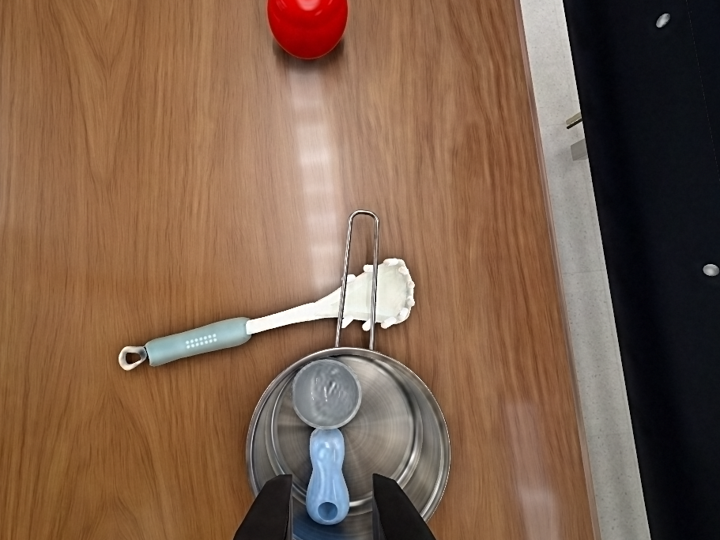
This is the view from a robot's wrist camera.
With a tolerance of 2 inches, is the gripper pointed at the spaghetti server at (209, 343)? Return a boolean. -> false
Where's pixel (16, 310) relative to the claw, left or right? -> Hmm, left.
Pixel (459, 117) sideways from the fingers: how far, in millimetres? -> Best guess: 83 millimetres right.
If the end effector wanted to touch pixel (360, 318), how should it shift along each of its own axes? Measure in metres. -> Move 0.018 metres right, 0.072 metres up and 0.034 metres forward.
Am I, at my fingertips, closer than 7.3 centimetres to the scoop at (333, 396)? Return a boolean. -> true
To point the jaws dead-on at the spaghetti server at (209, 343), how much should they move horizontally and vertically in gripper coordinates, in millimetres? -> Shift 65 millimetres left and 58 millimetres up.
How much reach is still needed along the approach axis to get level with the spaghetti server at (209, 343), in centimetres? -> 3.3 centimetres or so.
